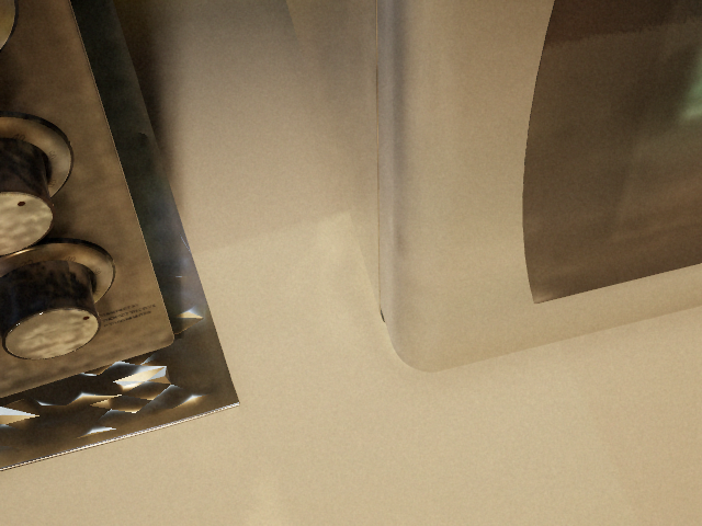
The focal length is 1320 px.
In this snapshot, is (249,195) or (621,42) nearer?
(621,42)

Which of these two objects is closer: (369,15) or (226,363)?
(369,15)

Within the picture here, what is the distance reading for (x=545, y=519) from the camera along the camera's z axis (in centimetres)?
45.4

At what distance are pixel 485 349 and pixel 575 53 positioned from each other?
150mm

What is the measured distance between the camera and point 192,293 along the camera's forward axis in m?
0.502

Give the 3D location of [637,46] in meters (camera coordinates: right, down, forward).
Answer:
(0.069, -0.052, 0.318)

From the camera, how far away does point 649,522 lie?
1.485 feet

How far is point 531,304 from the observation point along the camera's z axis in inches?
16.57

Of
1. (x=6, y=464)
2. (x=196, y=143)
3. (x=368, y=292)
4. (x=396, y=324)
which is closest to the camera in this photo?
(x=396, y=324)

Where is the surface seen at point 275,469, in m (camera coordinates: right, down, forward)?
(-0.027, 0.073, 0.467)

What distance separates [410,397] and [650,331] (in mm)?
93

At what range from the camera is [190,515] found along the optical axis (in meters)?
0.459

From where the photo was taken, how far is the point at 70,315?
0.381 meters

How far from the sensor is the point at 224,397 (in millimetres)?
479

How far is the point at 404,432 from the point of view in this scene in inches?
18.59

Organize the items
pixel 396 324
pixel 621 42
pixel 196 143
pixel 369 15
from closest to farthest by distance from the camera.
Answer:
pixel 621 42 < pixel 369 15 < pixel 396 324 < pixel 196 143

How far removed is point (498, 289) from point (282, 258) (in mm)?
127

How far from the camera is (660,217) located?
39.3 cm

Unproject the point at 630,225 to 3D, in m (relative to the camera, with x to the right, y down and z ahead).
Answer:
(0.083, -0.011, 0.392)

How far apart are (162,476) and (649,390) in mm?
177

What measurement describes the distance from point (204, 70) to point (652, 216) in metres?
0.235

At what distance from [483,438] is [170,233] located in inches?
5.76

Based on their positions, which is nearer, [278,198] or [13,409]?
[13,409]
